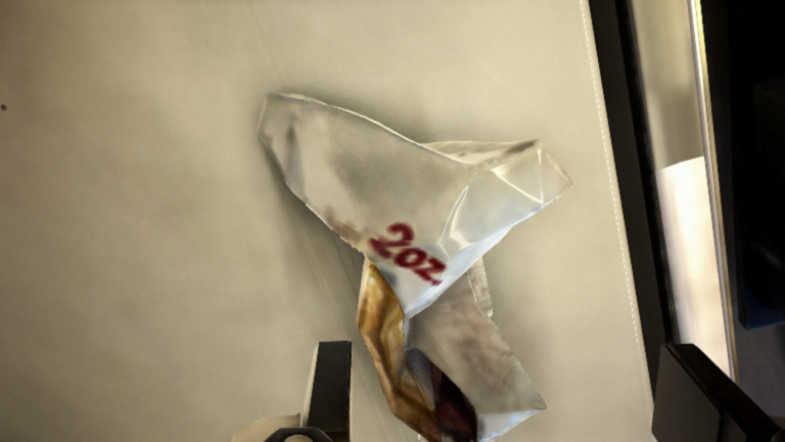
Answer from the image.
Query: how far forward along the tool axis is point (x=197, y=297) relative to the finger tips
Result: 3.7 cm.
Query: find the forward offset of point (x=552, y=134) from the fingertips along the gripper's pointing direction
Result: 3.1 cm.
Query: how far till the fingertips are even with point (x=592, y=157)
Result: 3.2 cm.
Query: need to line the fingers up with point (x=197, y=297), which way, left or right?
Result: Left.
